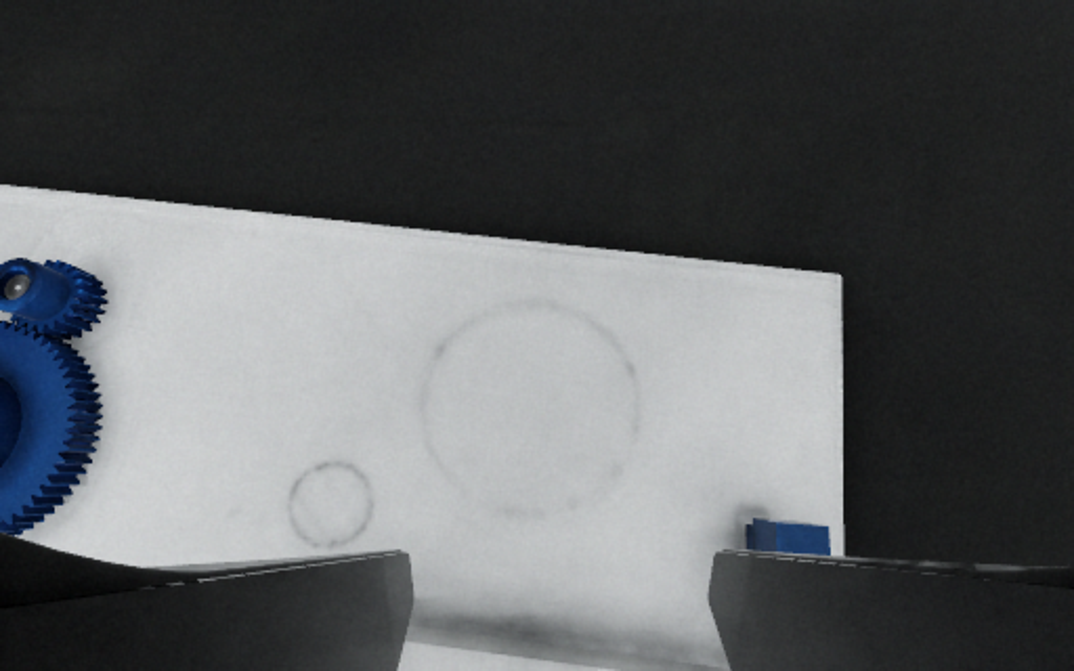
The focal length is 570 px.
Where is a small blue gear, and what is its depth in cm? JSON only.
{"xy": [57, 286], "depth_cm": 15.9}
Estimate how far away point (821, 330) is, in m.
0.169
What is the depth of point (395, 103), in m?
0.196
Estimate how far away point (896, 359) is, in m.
0.172
